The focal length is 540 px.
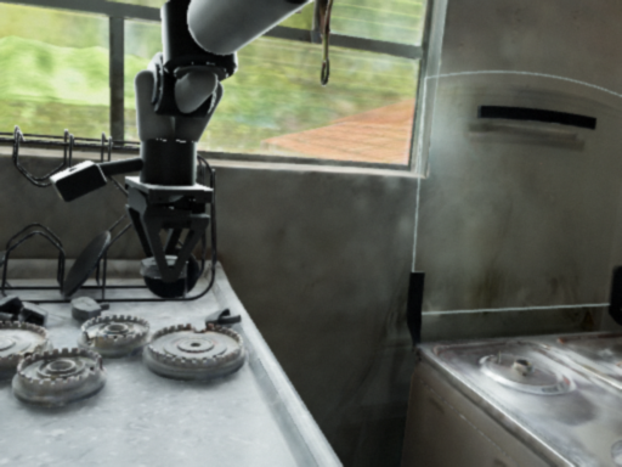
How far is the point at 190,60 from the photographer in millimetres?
451

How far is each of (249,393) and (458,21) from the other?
2.296 feet

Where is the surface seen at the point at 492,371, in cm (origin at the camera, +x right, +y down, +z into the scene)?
(25.8, 19.6, 77.0)

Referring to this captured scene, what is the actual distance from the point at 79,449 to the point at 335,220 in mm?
577

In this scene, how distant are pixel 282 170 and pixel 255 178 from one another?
1.71 inches

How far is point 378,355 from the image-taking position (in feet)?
3.15

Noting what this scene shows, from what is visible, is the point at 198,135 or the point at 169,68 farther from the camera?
the point at 198,135

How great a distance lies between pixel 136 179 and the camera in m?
0.58

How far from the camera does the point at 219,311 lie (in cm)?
59.6

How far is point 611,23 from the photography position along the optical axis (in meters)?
0.99

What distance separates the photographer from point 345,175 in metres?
0.87

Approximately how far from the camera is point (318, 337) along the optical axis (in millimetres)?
918

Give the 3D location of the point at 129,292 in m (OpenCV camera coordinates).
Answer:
(-0.238, 0.077, 0.710)

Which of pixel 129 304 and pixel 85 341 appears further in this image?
pixel 129 304

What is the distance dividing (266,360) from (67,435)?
183 millimetres

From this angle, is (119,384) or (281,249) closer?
(119,384)

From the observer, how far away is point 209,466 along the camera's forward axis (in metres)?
0.36
